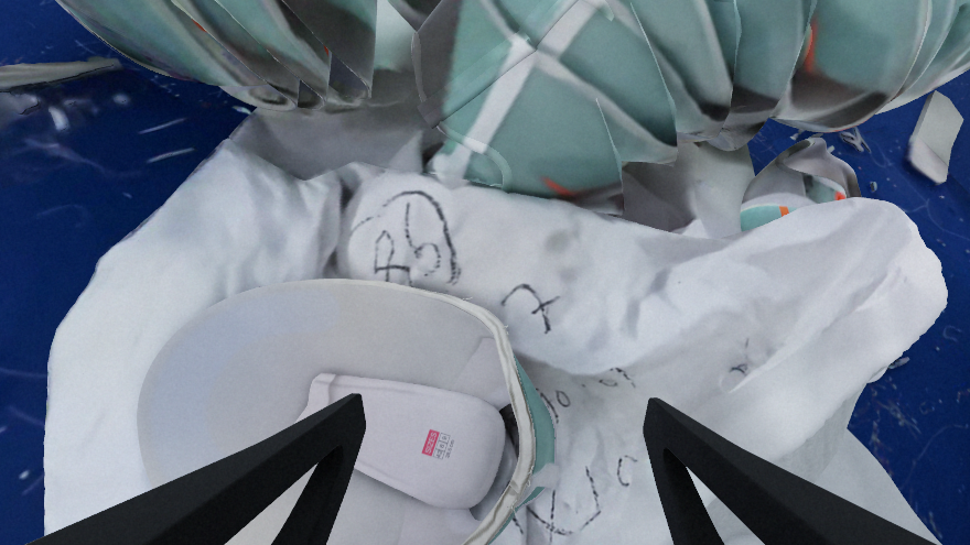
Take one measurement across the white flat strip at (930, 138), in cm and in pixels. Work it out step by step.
Real size: about 7.5 cm
Opposite edges: (912, 133), (953, 145)
Size in pixels = sqrt((953 - 912)^2 + (145 - 133)^2) = 43 px
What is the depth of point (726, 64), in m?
0.238
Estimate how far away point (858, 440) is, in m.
0.405
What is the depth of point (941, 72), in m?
0.315
